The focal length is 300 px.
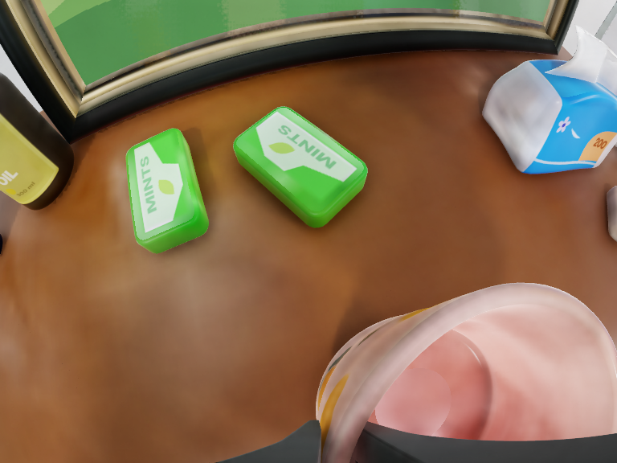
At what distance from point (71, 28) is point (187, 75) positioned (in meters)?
0.117

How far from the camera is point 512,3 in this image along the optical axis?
0.736 feet

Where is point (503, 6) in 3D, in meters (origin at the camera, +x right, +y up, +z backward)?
(0.223, 0.258, -0.228)

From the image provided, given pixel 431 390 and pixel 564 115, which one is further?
pixel 564 115

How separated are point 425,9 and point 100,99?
0.323 meters

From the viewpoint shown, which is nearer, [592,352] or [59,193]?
[592,352]

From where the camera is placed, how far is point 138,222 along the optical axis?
0.174 metres

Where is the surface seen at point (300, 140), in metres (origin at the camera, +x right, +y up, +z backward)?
(-0.006, 0.060, -0.194)

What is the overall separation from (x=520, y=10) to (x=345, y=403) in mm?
429

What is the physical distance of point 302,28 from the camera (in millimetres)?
229

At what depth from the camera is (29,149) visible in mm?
160

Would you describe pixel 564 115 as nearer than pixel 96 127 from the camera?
Yes

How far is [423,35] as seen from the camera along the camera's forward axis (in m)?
0.244

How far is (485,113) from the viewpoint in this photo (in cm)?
22.0

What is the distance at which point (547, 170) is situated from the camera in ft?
0.666

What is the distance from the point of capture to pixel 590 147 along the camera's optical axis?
0.190 meters

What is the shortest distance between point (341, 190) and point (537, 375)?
0.143 metres
